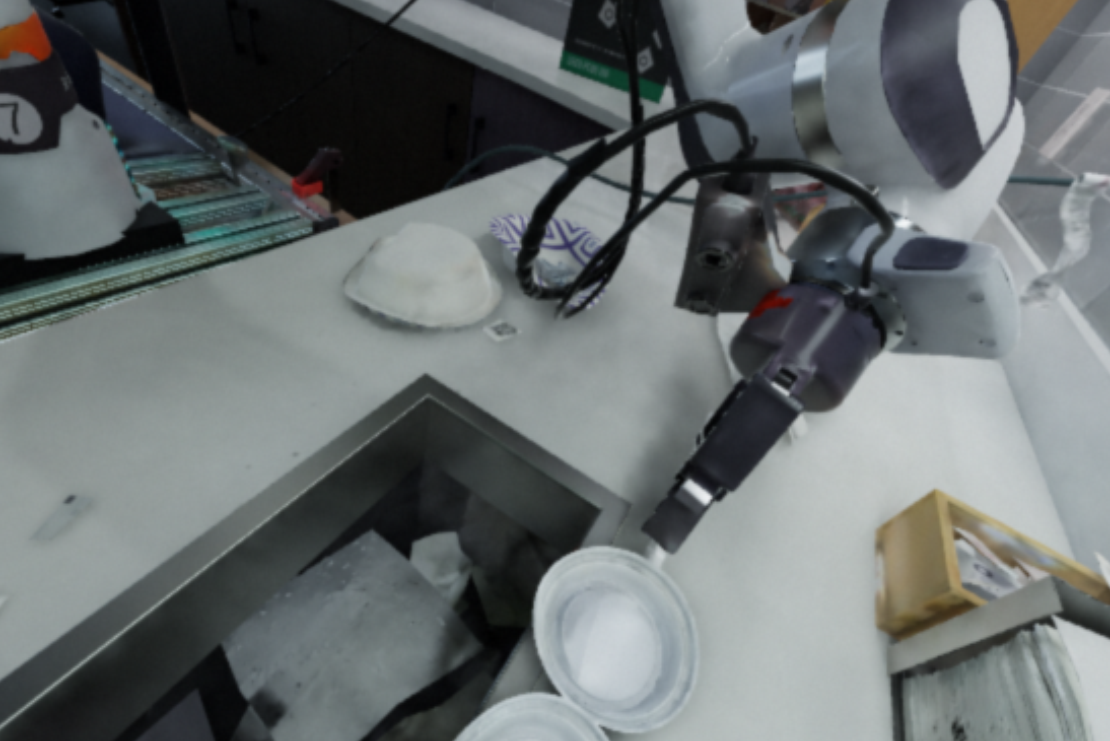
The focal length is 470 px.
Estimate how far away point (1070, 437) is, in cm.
48.3
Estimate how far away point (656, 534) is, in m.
0.257
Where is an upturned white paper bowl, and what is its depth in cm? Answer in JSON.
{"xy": [451, 277], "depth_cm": 40.5}
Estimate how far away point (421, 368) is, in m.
0.371
